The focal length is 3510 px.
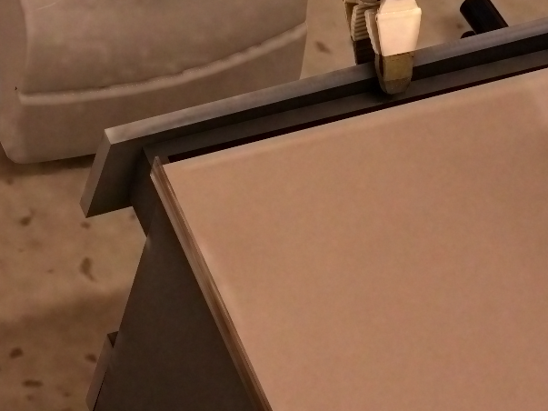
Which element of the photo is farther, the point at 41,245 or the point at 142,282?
the point at 41,245

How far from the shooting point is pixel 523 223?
319.3 cm

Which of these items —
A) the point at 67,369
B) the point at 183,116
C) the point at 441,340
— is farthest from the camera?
the point at 67,369

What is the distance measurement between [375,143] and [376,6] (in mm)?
225

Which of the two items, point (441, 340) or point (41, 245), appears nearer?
point (441, 340)

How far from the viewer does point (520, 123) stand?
3252mm

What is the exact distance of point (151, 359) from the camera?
3.318 metres

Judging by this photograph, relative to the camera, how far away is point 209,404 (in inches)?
125.73

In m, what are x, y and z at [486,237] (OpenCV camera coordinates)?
(0.192, 0.029, 3.177)

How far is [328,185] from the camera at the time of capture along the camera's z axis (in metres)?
3.174

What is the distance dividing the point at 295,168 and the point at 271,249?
9.1 centimetres

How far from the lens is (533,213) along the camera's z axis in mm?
3201

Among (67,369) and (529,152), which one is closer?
(529,152)

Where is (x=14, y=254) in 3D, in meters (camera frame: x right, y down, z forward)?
(-0.302, 0.057, 4.071)

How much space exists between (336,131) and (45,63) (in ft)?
2.636

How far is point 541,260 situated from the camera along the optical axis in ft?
10.418

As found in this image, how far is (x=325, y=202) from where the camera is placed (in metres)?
3.165

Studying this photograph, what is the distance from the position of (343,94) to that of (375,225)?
0.860 feet

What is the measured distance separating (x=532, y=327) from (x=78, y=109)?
3.302 feet

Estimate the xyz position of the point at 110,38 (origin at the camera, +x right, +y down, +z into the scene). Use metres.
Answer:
(-0.184, -0.188, 3.941)

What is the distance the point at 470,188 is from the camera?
3202mm

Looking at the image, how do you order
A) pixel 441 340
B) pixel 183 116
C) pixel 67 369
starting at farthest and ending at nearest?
1. pixel 67 369
2. pixel 183 116
3. pixel 441 340

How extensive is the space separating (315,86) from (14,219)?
0.816 metres
